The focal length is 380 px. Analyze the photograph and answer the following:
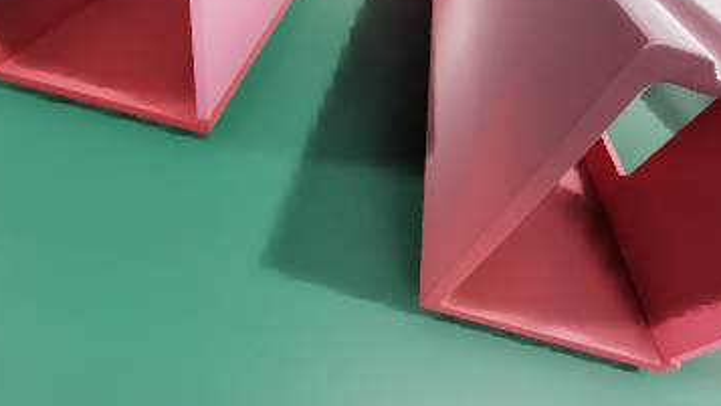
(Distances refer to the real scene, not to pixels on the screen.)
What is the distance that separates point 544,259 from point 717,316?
0.084ft

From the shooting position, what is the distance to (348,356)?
66 millimetres

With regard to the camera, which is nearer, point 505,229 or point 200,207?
point 505,229

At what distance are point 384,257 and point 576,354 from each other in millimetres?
39

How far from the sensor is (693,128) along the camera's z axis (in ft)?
0.24

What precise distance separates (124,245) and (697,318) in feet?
0.31

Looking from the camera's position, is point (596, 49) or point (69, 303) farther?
point (69, 303)

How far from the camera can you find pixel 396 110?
10.5cm

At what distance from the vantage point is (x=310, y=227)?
0.253ft

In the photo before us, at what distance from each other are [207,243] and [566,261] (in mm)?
70

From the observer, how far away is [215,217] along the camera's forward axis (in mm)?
73

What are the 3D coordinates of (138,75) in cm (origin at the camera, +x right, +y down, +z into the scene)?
(-4.9, -2.9, 8.1)

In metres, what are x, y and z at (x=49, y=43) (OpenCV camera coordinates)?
(-0.069, -0.036, 0.080)

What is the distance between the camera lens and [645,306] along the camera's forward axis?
77mm

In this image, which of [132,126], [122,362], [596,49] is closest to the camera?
[596,49]

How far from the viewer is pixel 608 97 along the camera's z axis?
3.2 cm

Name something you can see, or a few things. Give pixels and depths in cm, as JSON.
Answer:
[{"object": "long red beam", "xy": [546, 39], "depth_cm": 4.3}]

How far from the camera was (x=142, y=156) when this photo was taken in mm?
76
